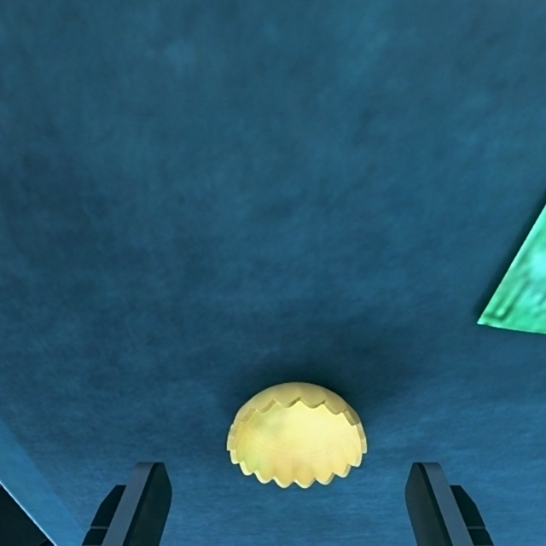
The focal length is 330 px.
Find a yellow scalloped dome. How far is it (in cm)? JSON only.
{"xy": [319, 434], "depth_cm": 12.8}
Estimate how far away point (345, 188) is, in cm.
8.8
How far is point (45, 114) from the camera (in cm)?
7.9
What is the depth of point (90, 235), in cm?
9.4
